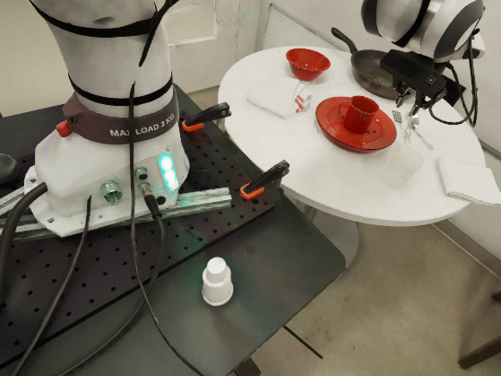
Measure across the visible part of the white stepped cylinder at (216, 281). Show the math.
Physical span ≈ 3.5 cm
Endpoints: (203, 281), (231, 281)
Apparent span = 231 − 203 = 28 px
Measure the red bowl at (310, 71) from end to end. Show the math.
Physical span ≈ 15.4 cm
Endpoints: (288, 65), (330, 65)
Apparent span = 330 − 288 = 42 px
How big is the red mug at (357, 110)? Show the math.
Physical span ≈ 11.3 cm
Endpoints: (346, 128), (366, 97)
Apparent span = √((366 − 346)² + (128 − 97)²) = 37 px
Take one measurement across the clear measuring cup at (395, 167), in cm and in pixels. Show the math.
Physical span ≈ 11.1 cm
Endpoints: (383, 180), (412, 149)
Apparent span = √((412 − 383)² + (180 − 149)²) = 42 px
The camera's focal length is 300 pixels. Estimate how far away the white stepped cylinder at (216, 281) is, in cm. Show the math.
Distance = focal length × physical span ÷ apparent span = 300 × 3.5 ÷ 28 = 37.5 cm
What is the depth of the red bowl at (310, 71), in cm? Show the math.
Distance = focal length × physical span ÷ apparent span = 300 × 15.4 ÷ 42 = 110.0 cm
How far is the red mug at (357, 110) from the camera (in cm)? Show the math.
Distance = focal length × physical span ÷ apparent span = 300 × 11.3 ÷ 37 = 91.6 cm
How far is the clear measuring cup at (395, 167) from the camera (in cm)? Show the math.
Distance = focal length × physical span ÷ apparent span = 300 × 11.1 ÷ 42 = 79.3 cm
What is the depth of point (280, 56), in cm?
117.7
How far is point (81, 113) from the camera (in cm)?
34.6
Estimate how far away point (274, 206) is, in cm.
53.4
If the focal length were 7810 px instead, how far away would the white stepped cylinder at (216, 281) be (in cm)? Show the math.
Distance = focal length × physical span ÷ apparent span = 7810 × 3.5 ÷ 28 = 976.2 cm
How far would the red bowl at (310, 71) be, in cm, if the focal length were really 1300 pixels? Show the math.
Distance = focal length × physical span ÷ apparent span = 1300 × 15.4 ÷ 42 = 476.7 cm
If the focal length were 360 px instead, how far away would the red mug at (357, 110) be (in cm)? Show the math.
Distance = focal length × physical span ÷ apparent span = 360 × 11.3 ÷ 37 = 109.9 cm
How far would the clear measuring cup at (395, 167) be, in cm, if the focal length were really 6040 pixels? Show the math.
Distance = focal length × physical span ÷ apparent span = 6040 × 11.1 ÷ 42 = 1596.3 cm
